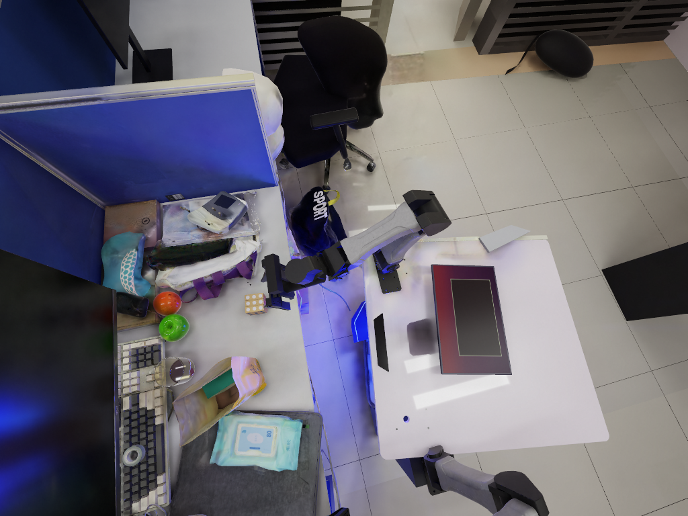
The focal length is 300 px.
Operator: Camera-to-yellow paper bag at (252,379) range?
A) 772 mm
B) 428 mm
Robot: A
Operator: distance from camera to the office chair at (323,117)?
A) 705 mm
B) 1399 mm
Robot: B
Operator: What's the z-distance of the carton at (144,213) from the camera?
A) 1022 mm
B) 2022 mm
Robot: A
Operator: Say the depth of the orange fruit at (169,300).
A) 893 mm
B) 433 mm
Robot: A
